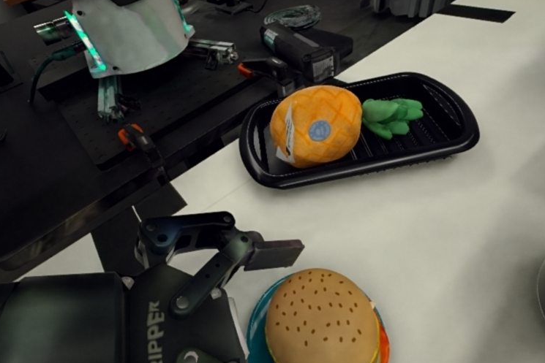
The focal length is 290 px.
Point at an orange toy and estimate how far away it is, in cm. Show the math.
Location: (314, 121)
Opposite edges: (335, 87), (353, 146)
Size in pixels = sqrt((353 - 335)**2 + (146 - 87)**2) = 62 px
True size ~ 6.4 cm
Distance = focal length * true size / size in pixels = 290 * 6.4 / 62 = 29.9 cm
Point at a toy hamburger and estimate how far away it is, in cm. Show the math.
Location: (323, 339)
Opposite edges: (270, 352), (378, 316)
Size in pixels = sqrt((378 - 270)**2 + (352 - 316)**2) = 114 px
True size ~ 6.5 cm
Distance = focal length * true size / size in pixels = 290 * 6.5 / 114 = 16.5 cm
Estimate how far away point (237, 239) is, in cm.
18.4
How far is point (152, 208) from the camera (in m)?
0.34
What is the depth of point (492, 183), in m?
0.28
